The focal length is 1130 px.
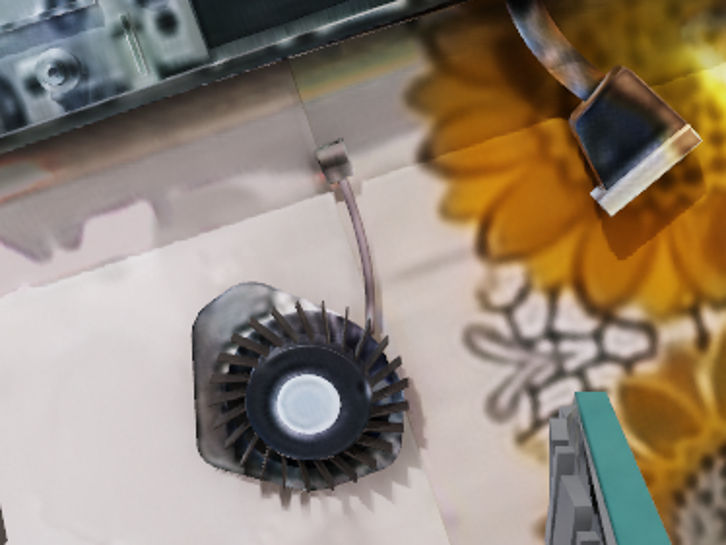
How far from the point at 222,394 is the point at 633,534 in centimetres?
8.4

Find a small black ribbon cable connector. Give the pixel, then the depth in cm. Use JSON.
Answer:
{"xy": [602, 127], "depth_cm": 17.3}

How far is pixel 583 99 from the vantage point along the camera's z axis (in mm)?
173

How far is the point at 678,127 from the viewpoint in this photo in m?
0.173

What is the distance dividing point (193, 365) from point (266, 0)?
0.062m

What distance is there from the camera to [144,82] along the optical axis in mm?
165

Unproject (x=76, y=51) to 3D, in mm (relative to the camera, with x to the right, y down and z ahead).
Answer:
(-41, -32, 164)

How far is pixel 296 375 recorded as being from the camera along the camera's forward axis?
0.596 ft

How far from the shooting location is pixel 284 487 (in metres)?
0.188

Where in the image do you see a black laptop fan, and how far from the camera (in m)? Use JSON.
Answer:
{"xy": [255, 352], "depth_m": 0.181}

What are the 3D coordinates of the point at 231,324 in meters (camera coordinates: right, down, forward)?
(-0.022, 0.009, 0.186)

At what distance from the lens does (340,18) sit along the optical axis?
0.161 meters

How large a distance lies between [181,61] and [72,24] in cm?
1.6

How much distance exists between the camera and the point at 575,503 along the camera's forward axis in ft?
0.410

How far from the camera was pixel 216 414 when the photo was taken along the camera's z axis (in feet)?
0.625
